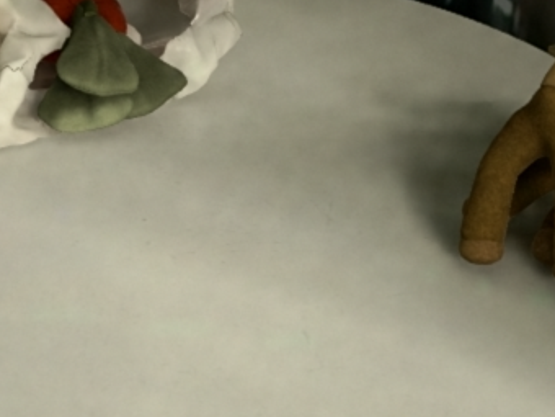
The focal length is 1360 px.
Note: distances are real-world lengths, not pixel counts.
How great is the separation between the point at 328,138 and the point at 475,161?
107 mm

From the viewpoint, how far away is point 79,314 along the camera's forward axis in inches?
29.95

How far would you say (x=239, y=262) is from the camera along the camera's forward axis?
82.1cm

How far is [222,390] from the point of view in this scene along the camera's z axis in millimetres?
703

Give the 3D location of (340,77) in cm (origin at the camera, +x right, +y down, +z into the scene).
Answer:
(5.1, -10.5, 109.7)

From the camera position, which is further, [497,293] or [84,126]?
[84,126]

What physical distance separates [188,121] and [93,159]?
0.308ft

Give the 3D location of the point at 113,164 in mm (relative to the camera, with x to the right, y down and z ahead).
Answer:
(-112, -30, 934)

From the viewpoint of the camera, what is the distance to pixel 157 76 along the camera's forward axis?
39.25 inches

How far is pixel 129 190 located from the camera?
0.900m

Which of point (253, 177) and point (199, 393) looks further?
point (253, 177)

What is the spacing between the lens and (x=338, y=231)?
2.826ft

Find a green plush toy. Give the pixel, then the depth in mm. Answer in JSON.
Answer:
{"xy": [100, 38], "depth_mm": 984}

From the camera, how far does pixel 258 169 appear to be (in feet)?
3.075

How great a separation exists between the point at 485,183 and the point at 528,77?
31.7 cm

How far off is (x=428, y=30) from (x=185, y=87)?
27.6 centimetres

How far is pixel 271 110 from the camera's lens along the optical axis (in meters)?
1.031
